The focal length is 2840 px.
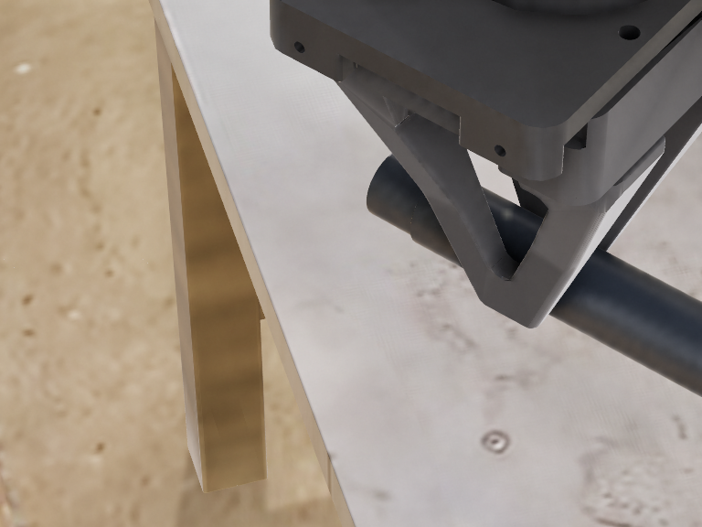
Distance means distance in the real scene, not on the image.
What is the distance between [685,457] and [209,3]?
0.849ft

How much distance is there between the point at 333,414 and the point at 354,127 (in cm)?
12.8

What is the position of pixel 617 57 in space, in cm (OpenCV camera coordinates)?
(4.7, -3.7, 50.5)

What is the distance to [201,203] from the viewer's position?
4.976 ft

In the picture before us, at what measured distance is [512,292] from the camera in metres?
0.59

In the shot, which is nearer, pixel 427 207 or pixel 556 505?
pixel 427 207

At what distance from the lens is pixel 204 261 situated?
1549 millimetres

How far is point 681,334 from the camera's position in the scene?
577 millimetres

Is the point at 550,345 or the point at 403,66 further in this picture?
the point at 550,345

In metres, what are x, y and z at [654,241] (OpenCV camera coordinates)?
(0.099, -0.007, 0.926)

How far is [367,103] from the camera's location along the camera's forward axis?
21.88 inches

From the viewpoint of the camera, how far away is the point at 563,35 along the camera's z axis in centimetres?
51.0

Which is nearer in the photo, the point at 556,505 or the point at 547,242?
the point at 547,242

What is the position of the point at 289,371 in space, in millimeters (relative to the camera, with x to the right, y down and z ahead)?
(-20, 34, 904)

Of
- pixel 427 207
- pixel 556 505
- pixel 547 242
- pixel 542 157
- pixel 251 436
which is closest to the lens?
pixel 542 157

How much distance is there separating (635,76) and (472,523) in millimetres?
354

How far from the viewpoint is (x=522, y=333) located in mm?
899

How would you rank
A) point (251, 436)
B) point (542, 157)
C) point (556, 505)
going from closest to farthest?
point (542, 157)
point (556, 505)
point (251, 436)

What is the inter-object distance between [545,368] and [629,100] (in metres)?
0.38

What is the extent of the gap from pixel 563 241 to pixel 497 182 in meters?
0.39

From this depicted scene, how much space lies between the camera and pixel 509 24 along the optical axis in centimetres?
51.2

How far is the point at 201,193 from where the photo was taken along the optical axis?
151.1 cm

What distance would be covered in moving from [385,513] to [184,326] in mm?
771
